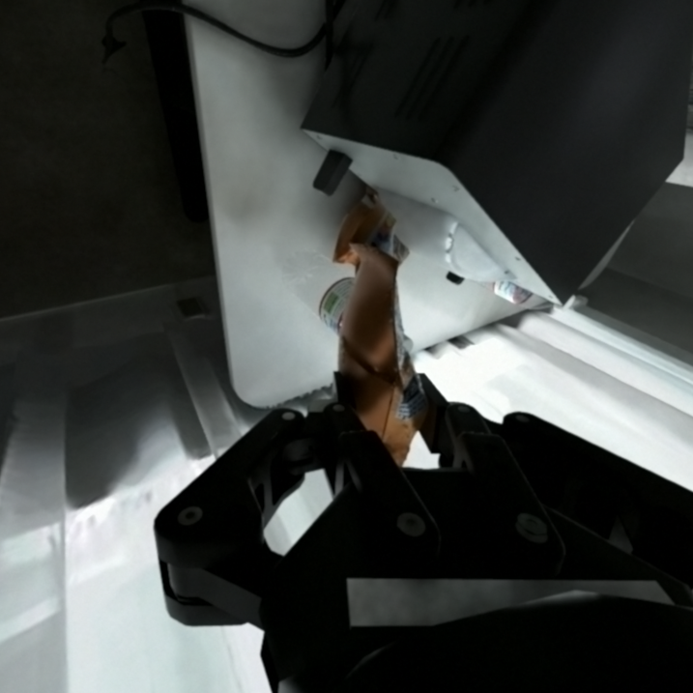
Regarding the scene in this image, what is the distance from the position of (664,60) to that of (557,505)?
14.20 inches

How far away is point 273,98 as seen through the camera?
11.90 inches

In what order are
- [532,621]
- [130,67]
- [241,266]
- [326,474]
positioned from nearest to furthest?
[532,621]
[326,474]
[241,266]
[130,67]

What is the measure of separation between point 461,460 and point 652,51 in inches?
13.76

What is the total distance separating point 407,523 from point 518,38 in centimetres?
25.0

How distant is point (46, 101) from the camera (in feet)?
2.19

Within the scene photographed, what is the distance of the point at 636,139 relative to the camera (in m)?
0.32

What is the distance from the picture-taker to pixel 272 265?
1.322 ft

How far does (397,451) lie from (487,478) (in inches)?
2.90

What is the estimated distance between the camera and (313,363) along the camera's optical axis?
1.825ft

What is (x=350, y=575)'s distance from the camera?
6.6 cm

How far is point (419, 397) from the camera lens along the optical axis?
137 millimetres

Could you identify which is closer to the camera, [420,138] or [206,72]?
[420,138]

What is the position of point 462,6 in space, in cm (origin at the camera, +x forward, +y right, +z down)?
(21.1, 7.0, -21.5)

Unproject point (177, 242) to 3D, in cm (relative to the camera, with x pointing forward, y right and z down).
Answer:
(99.8, -54.8, -33.5)

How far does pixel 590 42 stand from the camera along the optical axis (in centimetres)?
21.6

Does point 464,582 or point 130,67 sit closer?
point 464,582
